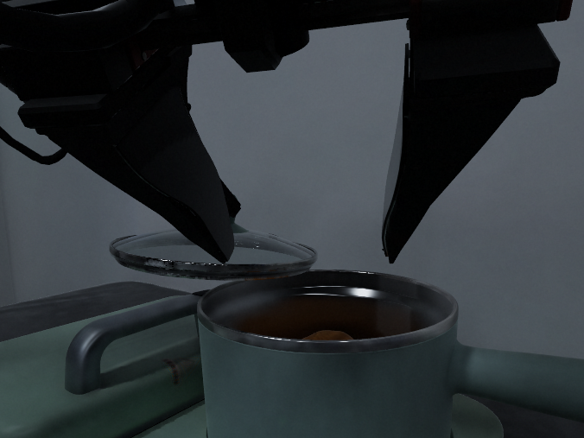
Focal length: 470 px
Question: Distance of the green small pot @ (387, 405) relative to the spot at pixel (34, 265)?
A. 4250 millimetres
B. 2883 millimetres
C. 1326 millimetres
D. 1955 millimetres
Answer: C

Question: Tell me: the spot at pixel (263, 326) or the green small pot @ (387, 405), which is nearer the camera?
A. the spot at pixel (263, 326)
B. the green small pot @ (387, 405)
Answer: B

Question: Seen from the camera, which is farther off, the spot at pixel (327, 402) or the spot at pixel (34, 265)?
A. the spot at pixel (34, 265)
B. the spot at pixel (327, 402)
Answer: A

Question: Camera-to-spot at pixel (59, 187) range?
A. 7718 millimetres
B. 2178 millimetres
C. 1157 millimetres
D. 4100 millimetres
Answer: C

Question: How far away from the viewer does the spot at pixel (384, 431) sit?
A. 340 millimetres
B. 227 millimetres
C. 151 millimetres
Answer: B

